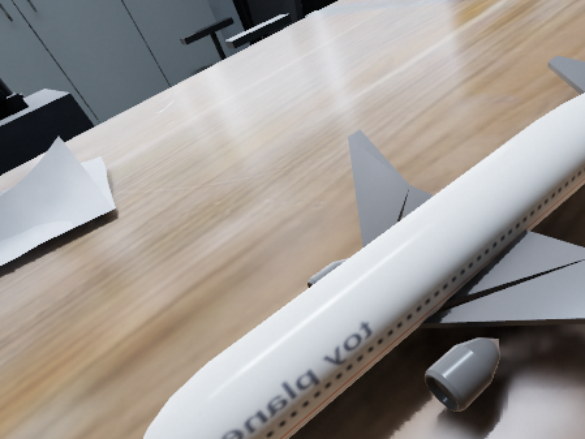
camera distance: point [326, 313] less than point [76, 125]?
[1] Yes [2] No
Answer:
1
What distance is point [218, 121] from the camera at?
[1] 145 millimetres [2] 460 millimetres [3] 82 millimetres [4] 258 millimetres
Answer:
4
depth from camera for point [386, 99]
[1] 196 millimetres [2] 599 millimetres [3] 342 millimetres [4] 112 millimetres
Answer:
1
Looking at this photo, what's the depth of point [170, 190]?
[1] 102 millimetres [2] 197 millimetres
Answer:
2
Estimate the true distance between point [386, 99] and point [205, 100].
[1] 16 millimetres [2] 70 millimetres [3] 33 millimetres [4] 150 millimetres
Answer:
4
Does point [287, 231] lie farther from the camera than point [205, 100]?
[1] Yes [2] No
Answer:
2
Tell me how far it is between point [326, 313] and point [287, 231].
[1] 46 millimetres [2] 74 millimetres
Answer:
2
